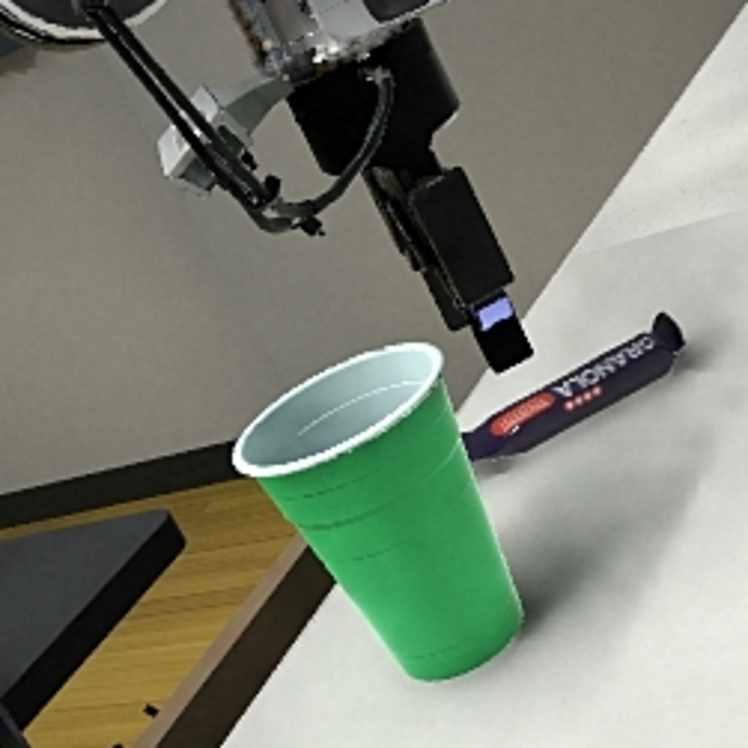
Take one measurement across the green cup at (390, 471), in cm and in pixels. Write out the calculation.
Actual span ~ 13.5 cm
Endpoints: (313, 377), (518, 628)
Span in pixels = sqrt((518 - 313)**2 + (628 - 377)**2) = 324 px
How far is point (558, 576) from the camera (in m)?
0.598
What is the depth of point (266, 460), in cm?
57.2
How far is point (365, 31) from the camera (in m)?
0.616
